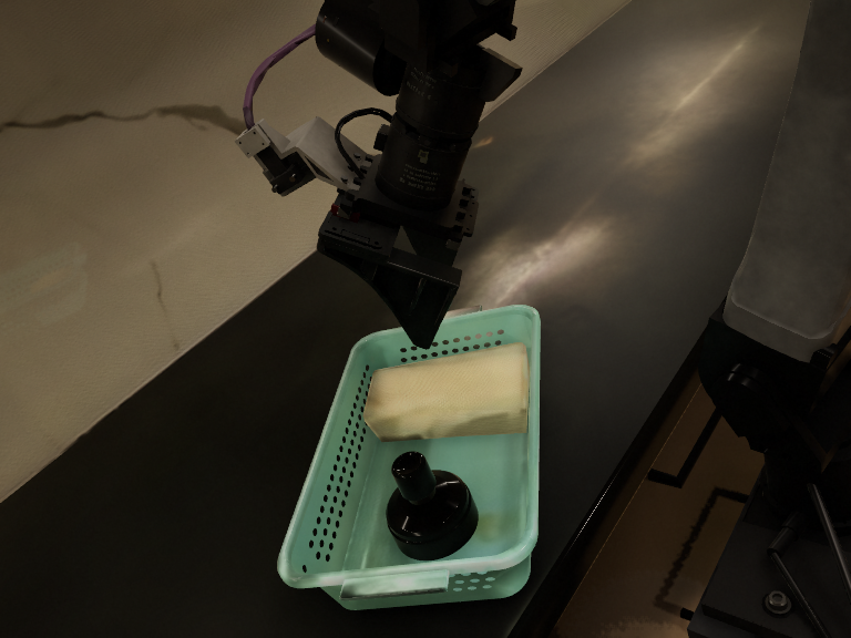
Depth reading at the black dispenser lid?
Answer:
526 millimeters
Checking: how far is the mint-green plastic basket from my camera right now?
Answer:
564 millimeters
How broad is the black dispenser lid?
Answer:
67 millimeters
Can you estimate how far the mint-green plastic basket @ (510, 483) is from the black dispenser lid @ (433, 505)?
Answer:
71 millimeters
